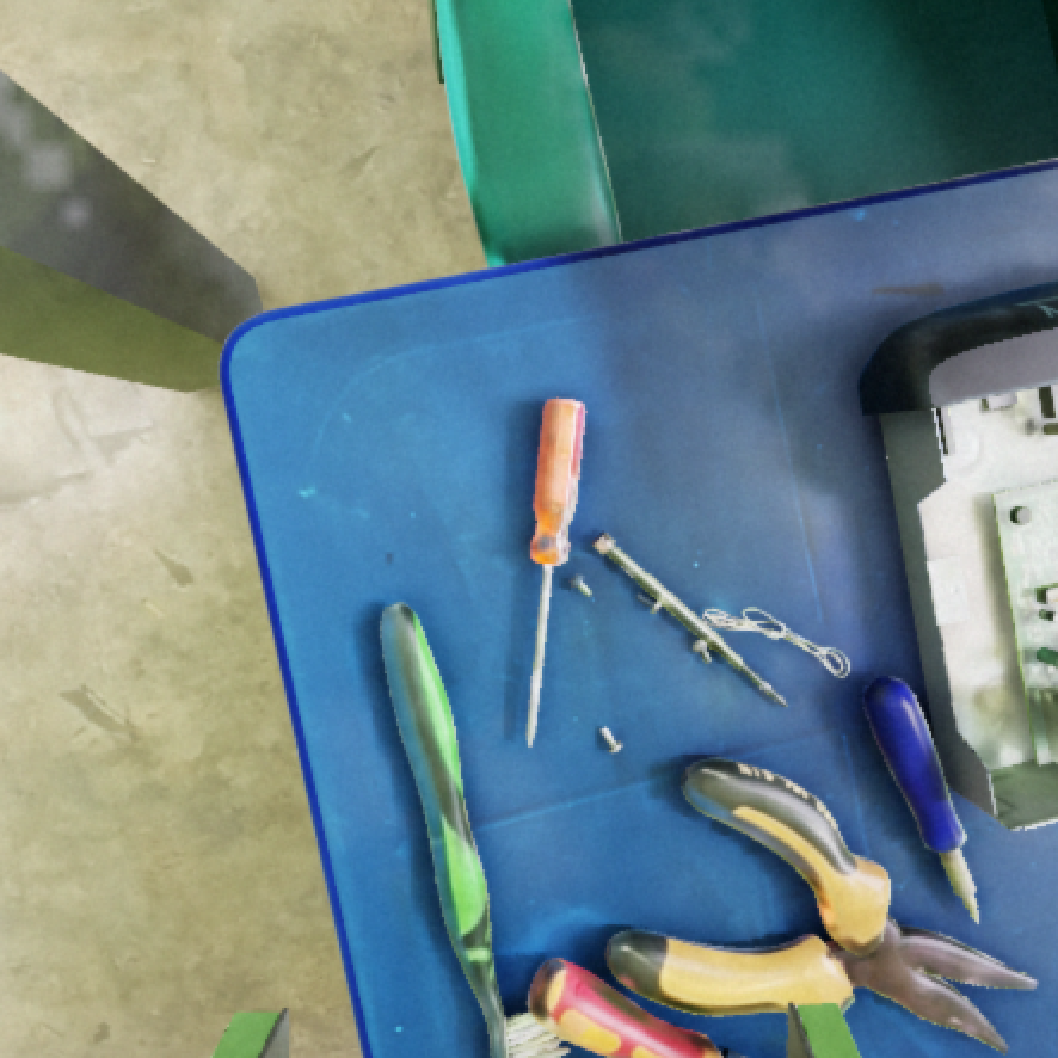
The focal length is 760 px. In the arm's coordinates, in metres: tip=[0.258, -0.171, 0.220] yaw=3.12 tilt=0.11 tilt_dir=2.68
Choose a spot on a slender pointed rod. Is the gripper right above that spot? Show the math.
Slender pointed rod: at (710, 634)
Where the gripper would land: (503, 747)
Offset right in the picture ≈ 0.077 m
Offset up in the picture ≈ 0.042 m
Picture right, in the arm's axes = (cos(yaw), sin(yaw)) = (cos(3.12), sin(3.12)) = (-1.000, 0.022)
Picture up, in the arm's axes = (-sin(yaw), cos(yaw)) = (-0.022, -1.000)
Move = offset right × picture right + offset up × picture up = 0.077 × (-1.000, 0.022) + 0.042 × (-0.022, -1.000) = (-0.078, -0.040) m
New position = tip + move = (0.258, -0.171) + (-0.078, -0.040) = (0.180, -0.211) m
Distance to move = √((-0.078)² + (-0.040)²) = 0.088 m
Lined up (within 0.02 m)? 0.088 ≥ 0.02, so no
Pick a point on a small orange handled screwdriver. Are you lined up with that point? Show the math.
Small orange handled screwdriver: at (550, 495)
Where the gripper would land: (503, 747)
Offset right in the picture ≈ 0.016 m
Offset up in the picture ≈ 0.094 m
Picture right, in the arm's axes = (cos(yaw), sin(yaw)) = (cos(3.12), sin(3.12)) = (-1.000, 0.022)
Picture up, in the arm's axes = (-sin(yaw), cos(yaw)) = (-0.022, -1.000)
Move = offset right × picture right + offset up × picture up = 0.016 × (-1.000, 0.022) + 0.094 × (-0.022, -1.000) = (-0.018, -0.094) m
New position = tip + move = (0.258, -0.171) + (-0.018, -0.094) = (0.240, -0.265) m
Distance to move = √((-0.018)² + (-0.094)²) = 0.096 m
Lined up (within 0.02 m)? 0.096 ≥ 0.02, so no
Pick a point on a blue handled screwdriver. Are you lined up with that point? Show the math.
Blue handled screwdriver: at (908, 770)
Where the gripper would land: (503, 747)
Offset right in the picture ≈ 0.149 m
Offset up in the picture ≈ -0.008 m
Picture right, in the arm's axes = (cos(yaw), sin(yaw)) = (cos(3.12), sin(3.12)) = (-1.000, 0.022)
Picture up, in the arm's axes = (-sin(yaw), cos(yaw)) = (-0.022, -1.000)
Move = offset right × picture right + offset up × picture up = 0.149 × (-1.000, 0.022) + (-0.008) × (-0.022, -1.000) = (-0.149, 0.011) m
New position = tip + move = (0.258, -0.171) + (-0.149, 0.011) = (0.109, -0.160) m
Distance to move = √((-0.149)² + 0.011²) = 0.149 m
Lined up (within 0.02 m)? 0.149 ≥ 0.02, so no
